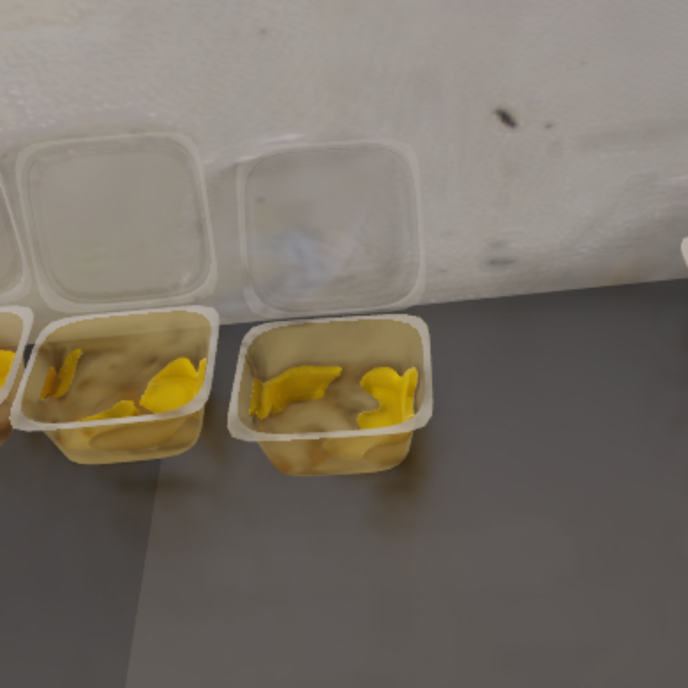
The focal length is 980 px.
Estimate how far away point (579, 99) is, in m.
0.68
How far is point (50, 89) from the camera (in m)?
0.64
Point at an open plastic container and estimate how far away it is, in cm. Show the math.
Position in the image: (127, 246)
Endpoints: (26, 233), (209, 210)
Size in the image = sqrt((209 - 26)**2 + (233 - 210)**2) = 184 px
Real size ~ 12.6 cm
Distance from the camera = focal length * real size / size in the image = 980 * 12.6 / 184 = 67.1 cm
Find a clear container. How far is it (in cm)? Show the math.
Position in the image: (327, 217)
Endpoints: (240, 234), (423, 222)
Size in the image = sqrt((423 - 240)**2 + (234 - 222)**2) = 183 px
Real size ~ 12.7 cm
Distance from the camera = focal length * real size / size in the image = 980 * 12.7 / 183 = 68.0 cm
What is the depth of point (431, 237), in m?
0.73
